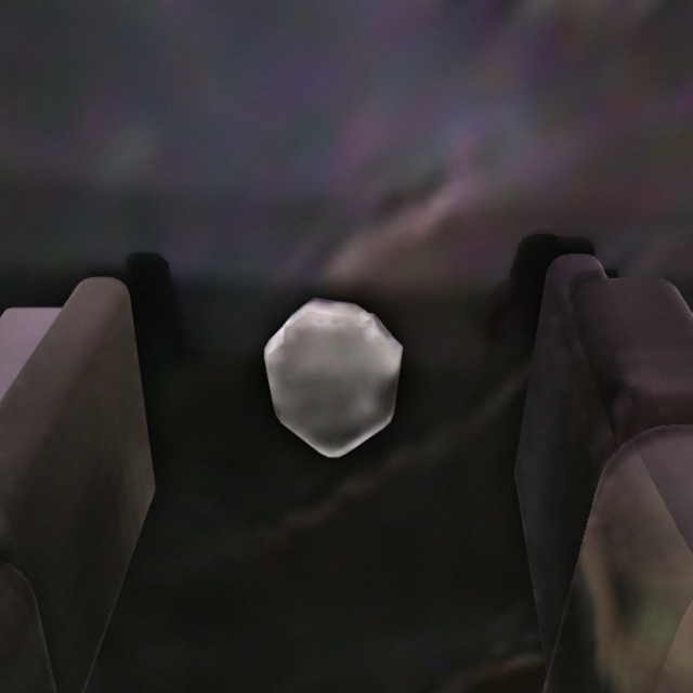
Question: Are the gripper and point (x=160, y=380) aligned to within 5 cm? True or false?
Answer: true

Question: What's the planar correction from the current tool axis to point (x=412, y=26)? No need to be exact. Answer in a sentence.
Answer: Go 1 cm right and 3 cm up.

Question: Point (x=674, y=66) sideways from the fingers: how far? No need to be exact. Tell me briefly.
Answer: From here, 3 cm right.

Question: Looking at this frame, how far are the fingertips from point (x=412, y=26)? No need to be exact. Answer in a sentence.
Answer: It's 3 cm.

